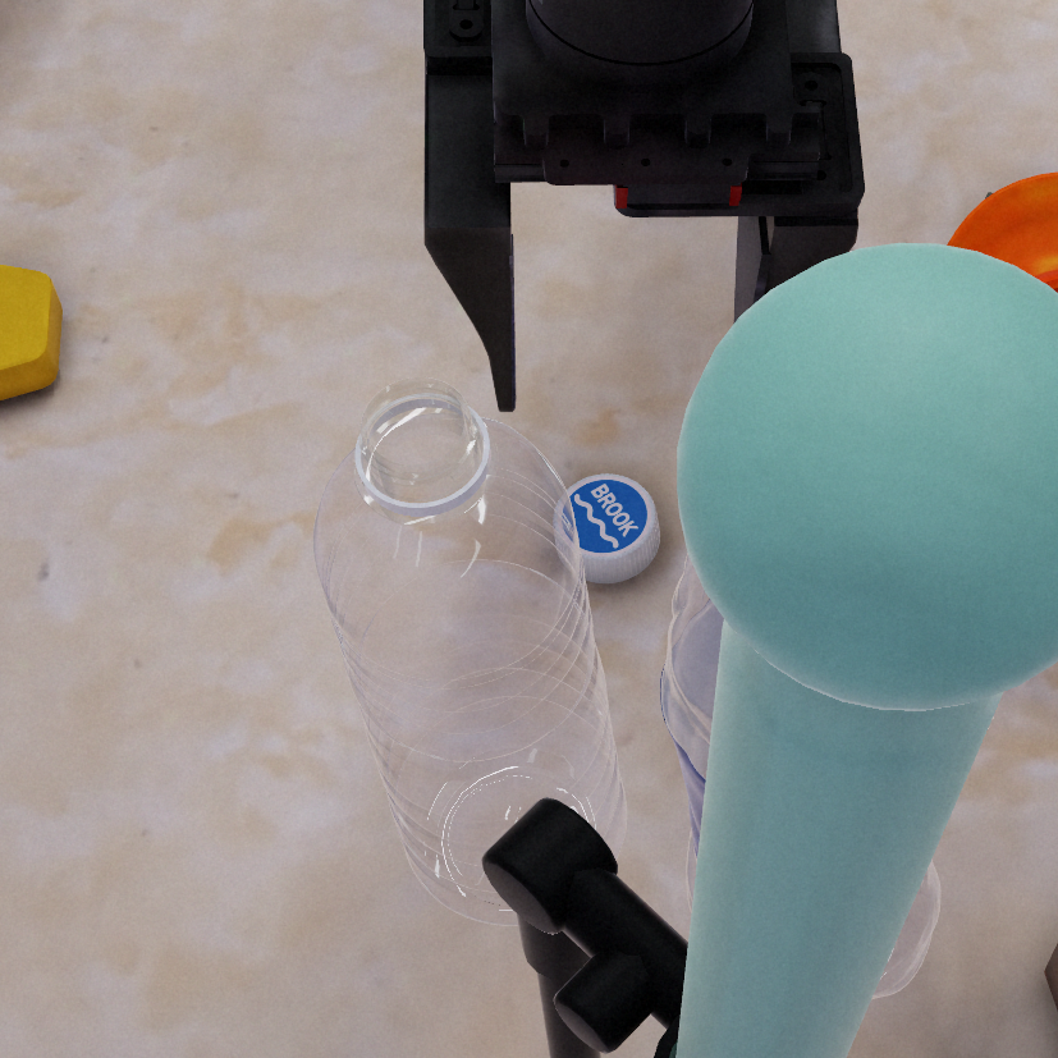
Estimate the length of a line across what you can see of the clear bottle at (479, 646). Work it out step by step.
True size ~ 6.1 cm
Edge pixels: (350, 684), (590, 614)
Size in the image = sqrt((590 - 350)**2 + (684 - 614)**2) = 250 px
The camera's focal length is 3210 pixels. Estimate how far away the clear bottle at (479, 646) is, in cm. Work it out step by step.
Depth = focal length * true size / size in the image = 3210 * 6.1 / 250 = 78.3 cm
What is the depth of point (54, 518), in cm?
96.0
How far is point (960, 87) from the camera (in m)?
1.01
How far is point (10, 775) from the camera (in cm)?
91.7
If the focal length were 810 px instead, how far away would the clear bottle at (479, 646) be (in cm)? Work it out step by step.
Depth = focal length * true size / size in the image = 810 * 6.1 / 250 = 19.8 cm
